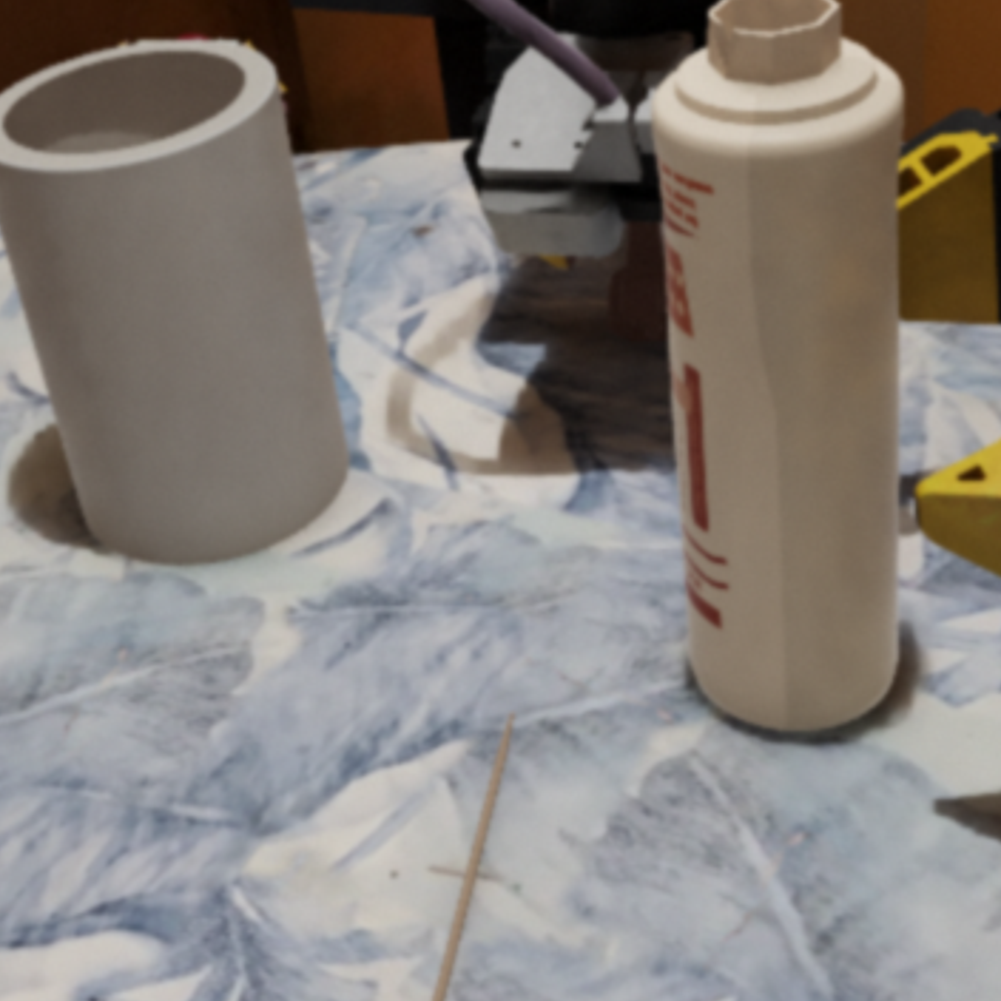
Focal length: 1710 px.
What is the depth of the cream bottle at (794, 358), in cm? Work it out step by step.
True size ≈ 5.5 cm
Opposite edges: (671, 358), (897, 358)
Size in the image = 897 − 671 = 226 px
Distance from the camera = focal length × true size / size in the image = 1710 × 5.5 / 226 = 41.6 cm
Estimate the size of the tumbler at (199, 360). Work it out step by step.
True size ≈ 17.5 cm
Opposite edges: (108, 48), (256, 551)
Size in the image = √((256 − 108)² + (551 − 48)²) = 524 px
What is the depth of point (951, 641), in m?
0.489
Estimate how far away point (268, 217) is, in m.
0.526
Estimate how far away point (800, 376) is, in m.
0.405
